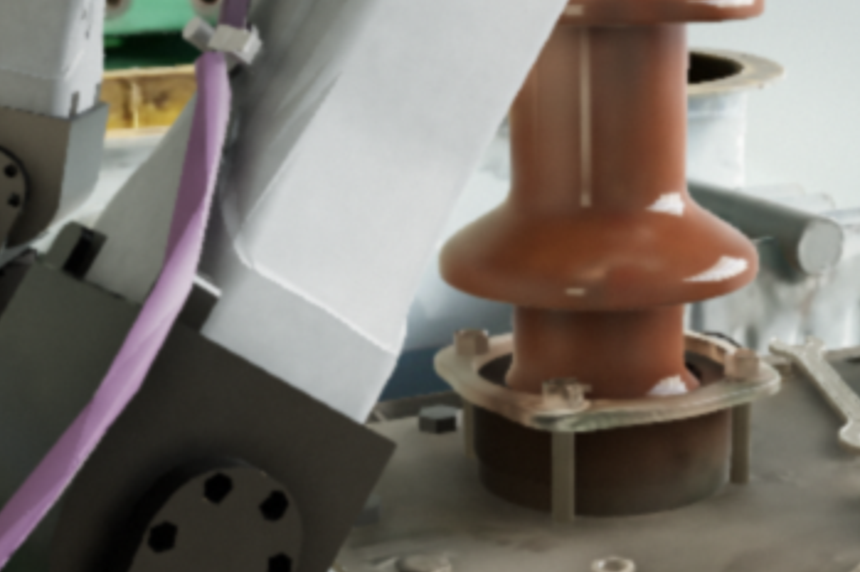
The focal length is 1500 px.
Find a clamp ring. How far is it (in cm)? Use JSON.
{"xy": [678, 449], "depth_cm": 60.7}
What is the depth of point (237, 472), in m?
0.290
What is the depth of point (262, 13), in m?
0.323
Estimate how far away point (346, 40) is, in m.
0.308
